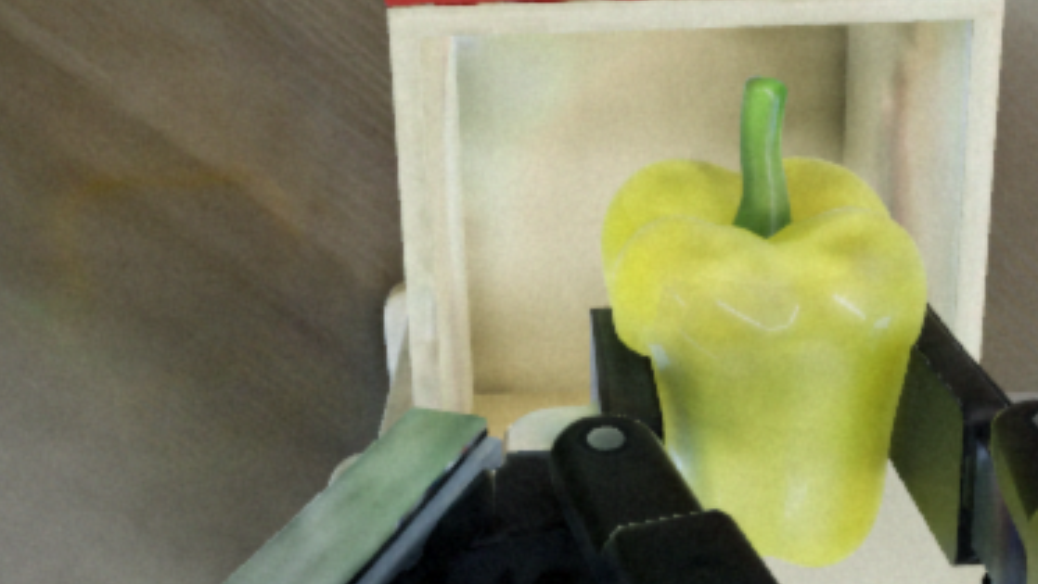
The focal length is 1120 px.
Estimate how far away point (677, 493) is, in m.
0.112
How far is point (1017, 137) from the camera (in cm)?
31.6
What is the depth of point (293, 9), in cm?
29.9
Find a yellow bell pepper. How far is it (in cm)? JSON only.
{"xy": [761, 296], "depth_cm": 14.4}
